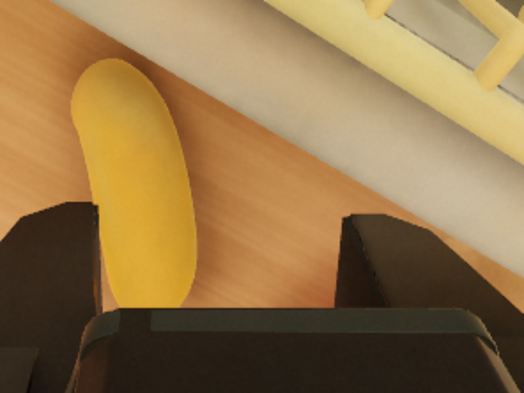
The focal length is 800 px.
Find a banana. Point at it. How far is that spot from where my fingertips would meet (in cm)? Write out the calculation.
Where the fingertips would meet: at (219, 268), depth ~ 12.6 cm
Banana: at (128, 177), depth ~ 20.6 cm
Forward = object depth - fingertip depth = 20.6 - 12.6 = 8.0 cm
Right of the fingertips ~ -1.9 cm
Down from the fingertips ~ -1.0 cm
Total distance = sqrt(forward**2 + right**2 + down**2) = sqrt(8.0**2 + (-1.9)**2 + (-1.0)**2) = 8.3 cm
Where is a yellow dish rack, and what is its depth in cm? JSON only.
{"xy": [370, 41], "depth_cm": 12.6}
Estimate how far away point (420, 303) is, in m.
0.096
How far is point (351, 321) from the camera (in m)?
0.054
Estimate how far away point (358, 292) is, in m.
0.109
